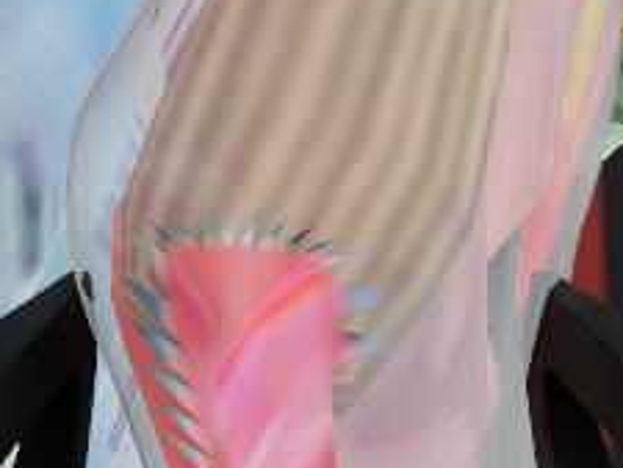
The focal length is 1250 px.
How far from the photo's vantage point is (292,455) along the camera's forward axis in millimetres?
142

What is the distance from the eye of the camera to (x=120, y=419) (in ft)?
1.250

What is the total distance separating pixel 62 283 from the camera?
0.162 m

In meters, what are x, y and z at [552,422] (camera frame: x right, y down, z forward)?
(0.031, 0.024, 0.162)

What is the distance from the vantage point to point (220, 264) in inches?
4.70

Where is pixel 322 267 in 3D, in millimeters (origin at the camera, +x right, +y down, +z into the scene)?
(1, 3, 120)

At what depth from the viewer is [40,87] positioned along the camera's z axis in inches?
9.55

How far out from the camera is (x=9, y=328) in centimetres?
14.2

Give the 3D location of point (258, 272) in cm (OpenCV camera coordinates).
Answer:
(-0.5, 0.4, 11.8)

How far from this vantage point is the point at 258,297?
117 millimetres

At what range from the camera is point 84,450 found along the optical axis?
0.545ft

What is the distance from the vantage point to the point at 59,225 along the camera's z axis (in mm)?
252
